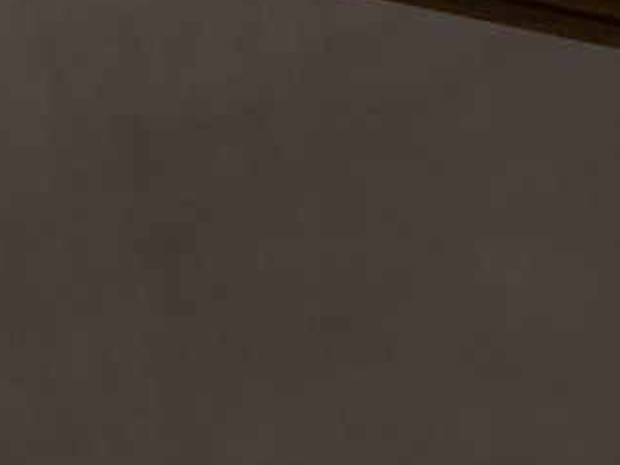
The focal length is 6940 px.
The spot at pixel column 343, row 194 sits 0.44 m from the camera.
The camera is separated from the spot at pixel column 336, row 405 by 0.44 m.
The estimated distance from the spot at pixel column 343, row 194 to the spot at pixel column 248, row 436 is 0.02 m.
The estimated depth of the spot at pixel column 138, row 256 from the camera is 0.44 m.
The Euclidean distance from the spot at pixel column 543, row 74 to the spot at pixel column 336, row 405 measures 0.03 m.
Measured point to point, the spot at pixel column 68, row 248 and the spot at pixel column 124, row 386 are 0.01 m apart.
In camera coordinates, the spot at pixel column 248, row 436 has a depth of 0.44 m.
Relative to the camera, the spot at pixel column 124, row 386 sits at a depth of 0.44 m.
